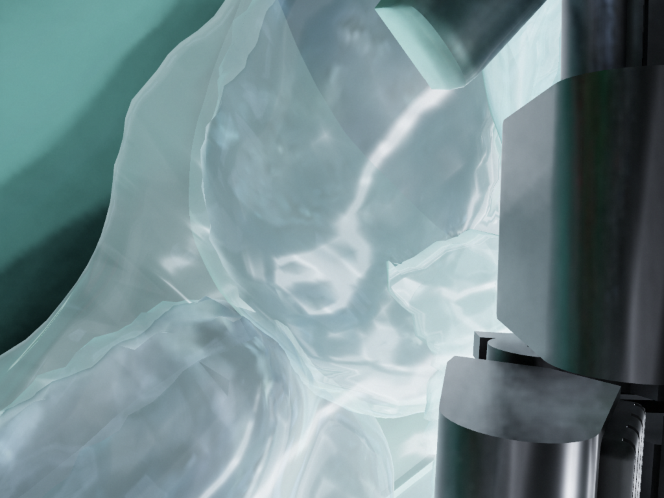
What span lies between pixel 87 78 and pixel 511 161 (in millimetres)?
150

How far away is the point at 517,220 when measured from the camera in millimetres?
61

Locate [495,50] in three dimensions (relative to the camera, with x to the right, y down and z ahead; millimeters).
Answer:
(26, -32, 98)

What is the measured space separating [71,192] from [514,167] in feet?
0.570

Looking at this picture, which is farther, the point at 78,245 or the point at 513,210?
the point at 78,245

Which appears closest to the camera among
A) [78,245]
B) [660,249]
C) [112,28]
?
[660,249]

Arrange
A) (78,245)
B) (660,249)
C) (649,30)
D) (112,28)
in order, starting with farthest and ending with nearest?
(78,245) → (112,28) → (649,30) → (660,249)

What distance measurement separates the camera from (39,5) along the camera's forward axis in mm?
157

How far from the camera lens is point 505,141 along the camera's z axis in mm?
67

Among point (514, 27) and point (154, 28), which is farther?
point (154, 28)

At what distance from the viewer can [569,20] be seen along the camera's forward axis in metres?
0.100

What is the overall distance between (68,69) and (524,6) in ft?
0.427

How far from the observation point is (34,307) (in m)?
0.225

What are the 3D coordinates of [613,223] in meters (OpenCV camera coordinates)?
(0.020, -0.002, 0.044)

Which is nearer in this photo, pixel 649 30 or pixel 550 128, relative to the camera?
pixel 550 128

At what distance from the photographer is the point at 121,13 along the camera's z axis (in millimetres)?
170

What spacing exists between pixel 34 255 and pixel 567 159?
0.665 ft

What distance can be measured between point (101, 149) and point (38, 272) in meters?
0.054

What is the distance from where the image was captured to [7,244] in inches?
7.89

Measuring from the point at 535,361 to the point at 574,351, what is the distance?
0.023 meters

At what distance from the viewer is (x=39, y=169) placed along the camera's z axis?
18.8cm

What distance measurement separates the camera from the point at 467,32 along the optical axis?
0.093 metres

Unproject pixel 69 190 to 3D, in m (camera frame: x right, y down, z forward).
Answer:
(-0.086, -0.019, 0.199)
